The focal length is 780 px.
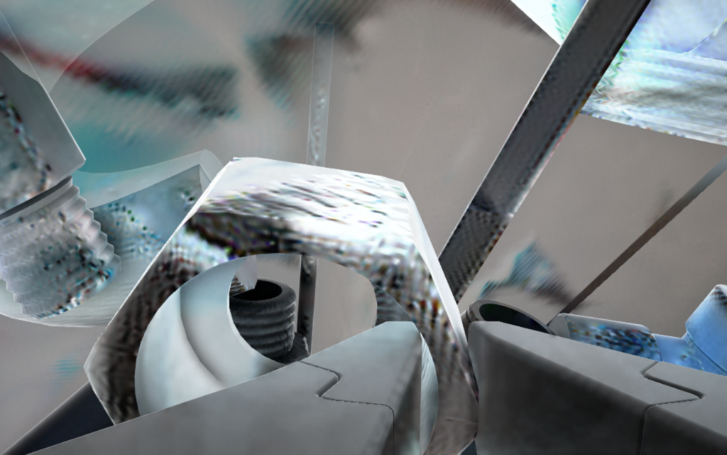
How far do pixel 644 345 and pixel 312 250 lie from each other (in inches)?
4.69

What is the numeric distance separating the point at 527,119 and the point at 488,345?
0.072 metres

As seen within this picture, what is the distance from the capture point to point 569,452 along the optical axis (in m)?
0.067

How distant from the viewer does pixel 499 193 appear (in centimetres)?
16.2

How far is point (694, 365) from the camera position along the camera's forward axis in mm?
182

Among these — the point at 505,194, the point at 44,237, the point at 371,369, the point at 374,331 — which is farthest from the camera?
the point at 505,194

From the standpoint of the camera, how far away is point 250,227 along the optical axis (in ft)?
0.291

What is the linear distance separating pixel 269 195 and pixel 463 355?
31 millimetres

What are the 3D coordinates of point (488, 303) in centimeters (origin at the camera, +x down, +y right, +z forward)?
(1.9, 3.1, 19.0)

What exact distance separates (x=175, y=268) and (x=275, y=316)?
90 mm

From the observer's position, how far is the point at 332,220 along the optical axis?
0.301 feet

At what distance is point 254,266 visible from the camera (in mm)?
184

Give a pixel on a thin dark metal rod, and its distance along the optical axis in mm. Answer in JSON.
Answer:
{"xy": [500, 203], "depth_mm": 163}

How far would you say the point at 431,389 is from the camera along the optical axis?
0.342ft

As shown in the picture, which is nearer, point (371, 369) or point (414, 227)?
point (371, 369)

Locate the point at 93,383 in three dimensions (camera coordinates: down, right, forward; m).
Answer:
(0.019, -0.033, 0.095)

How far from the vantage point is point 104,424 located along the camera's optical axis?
0.190 metres

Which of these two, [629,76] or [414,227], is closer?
[414,227]
